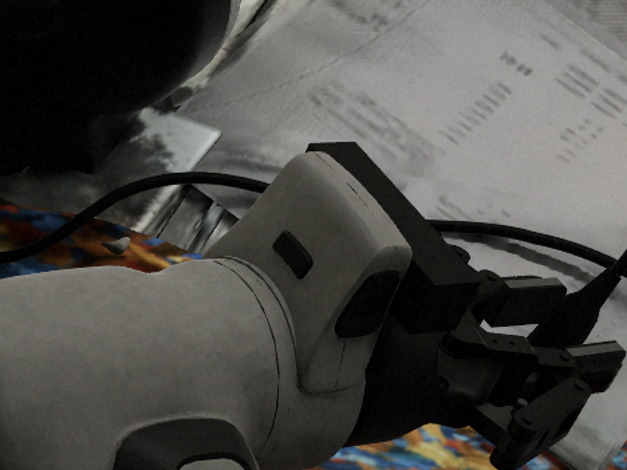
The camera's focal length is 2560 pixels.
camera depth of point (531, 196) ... 1254 mm
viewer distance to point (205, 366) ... 959 mm
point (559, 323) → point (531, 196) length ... 100 mm
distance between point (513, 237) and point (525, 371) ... 147 mm
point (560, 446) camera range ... 1160 mm
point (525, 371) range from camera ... 1094 mm
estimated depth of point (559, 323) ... 1174 mm
